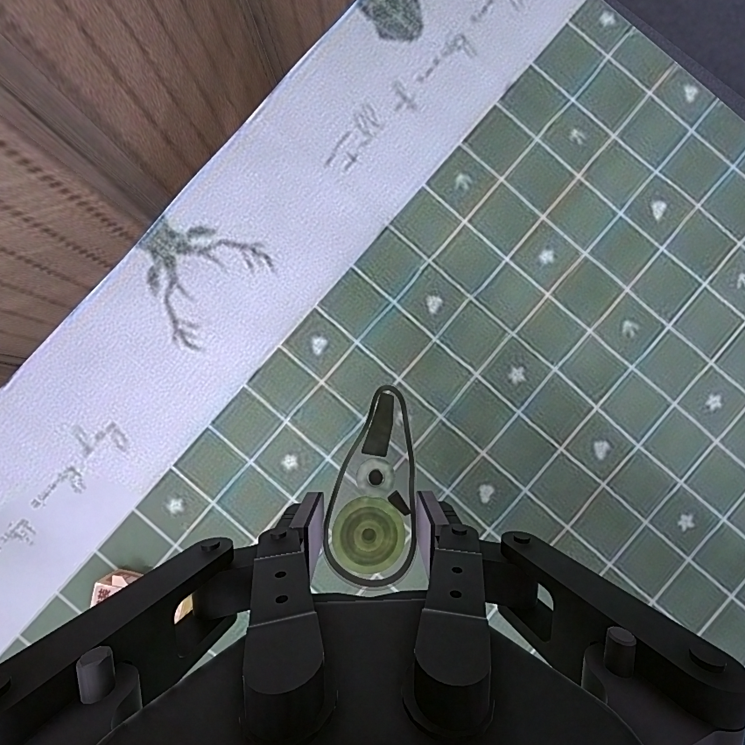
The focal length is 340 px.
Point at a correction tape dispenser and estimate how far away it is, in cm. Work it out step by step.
Location: (373, 475)
Edge pixels: (369, 405), (369, 590)
Apparent span = 590 - 405 = 185 px
Physical span: about 7.9 cm
Depth = focal length * physical span / apparent span = 340 * 7.9 / 185 = 14.5 cm
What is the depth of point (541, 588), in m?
0.30
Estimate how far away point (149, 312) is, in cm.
29.9
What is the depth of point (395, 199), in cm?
30.3
